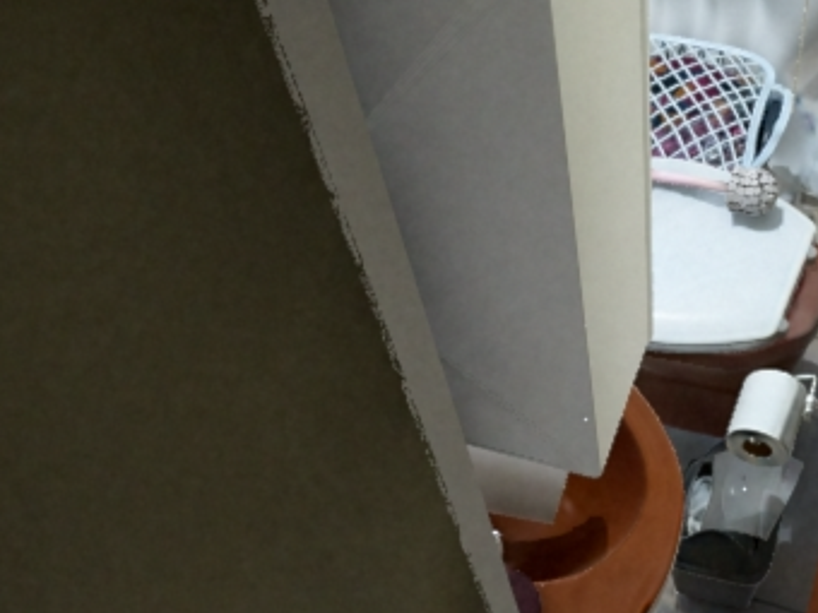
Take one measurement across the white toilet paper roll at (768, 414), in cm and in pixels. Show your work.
Actual size ~ 13.5 cm
Edge pixels: (752, 463), (783, 372)
Size in the image = sqrt((783 - 752)**2 + (463 - 372)**2) = 96 px
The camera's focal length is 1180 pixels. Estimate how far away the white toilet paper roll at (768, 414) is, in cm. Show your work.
Distance = focal length * actual size / size in the image = 1180 * 13.5 / 96 = 165.9 cm
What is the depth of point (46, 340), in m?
0.297
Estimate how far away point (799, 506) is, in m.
2.150
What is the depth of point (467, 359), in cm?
59.3
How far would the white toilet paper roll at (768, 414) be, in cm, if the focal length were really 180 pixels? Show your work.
Distance = focal length * actual size / size in the image = 180 * 13.5 / 96 = 25.3 cm
